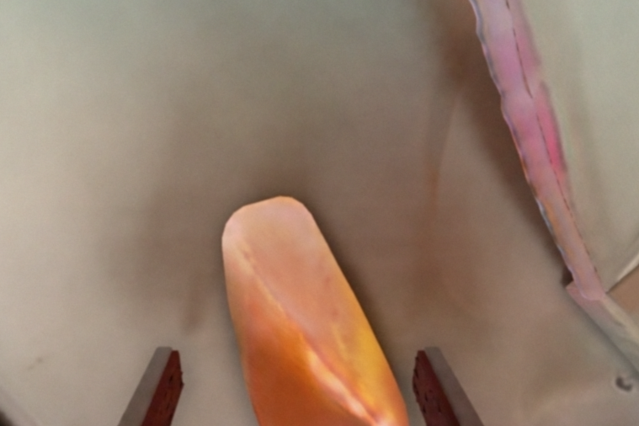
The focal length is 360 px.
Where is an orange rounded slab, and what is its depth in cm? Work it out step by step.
Pixel: (329, 389)
Edges: (241, 368), (370, 327)
Size in pixels = √((370 − 241)² + (368 − 327)²) = 135 px
Actual size ≈ 5.1 cm
Depth = focal length × actual size ÷ size in pixels = 360 × 5.1 ÷ 135 = 13.6 cm
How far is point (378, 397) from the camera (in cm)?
13.4
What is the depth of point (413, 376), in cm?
12.5
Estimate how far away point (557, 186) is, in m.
0.117
